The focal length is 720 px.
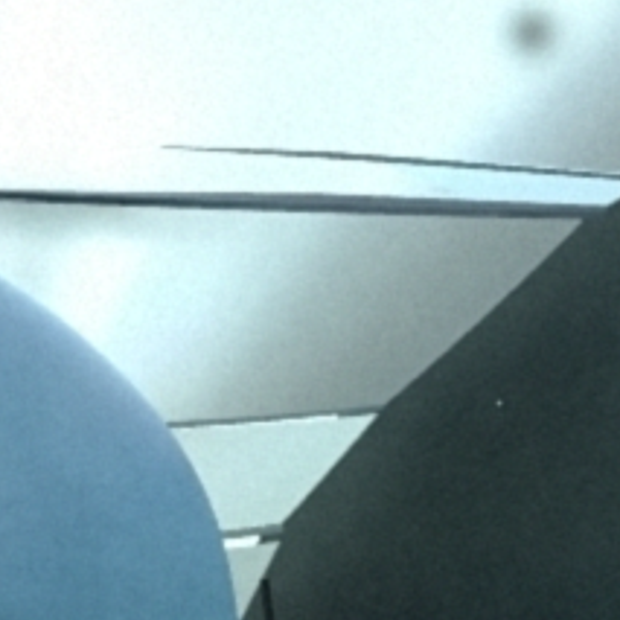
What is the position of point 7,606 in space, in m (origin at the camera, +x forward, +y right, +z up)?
(0.050, -0.022, -0.024)

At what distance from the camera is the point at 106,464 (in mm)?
69

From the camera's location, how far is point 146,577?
0.214 feet

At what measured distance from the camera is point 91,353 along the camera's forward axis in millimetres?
83

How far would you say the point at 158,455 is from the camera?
81 millimetres

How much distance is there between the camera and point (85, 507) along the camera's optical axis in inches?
2.47

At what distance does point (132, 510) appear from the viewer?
0.07 meters

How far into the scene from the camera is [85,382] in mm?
75

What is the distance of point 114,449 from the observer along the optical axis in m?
0.07

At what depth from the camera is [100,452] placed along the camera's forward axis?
0.228ft
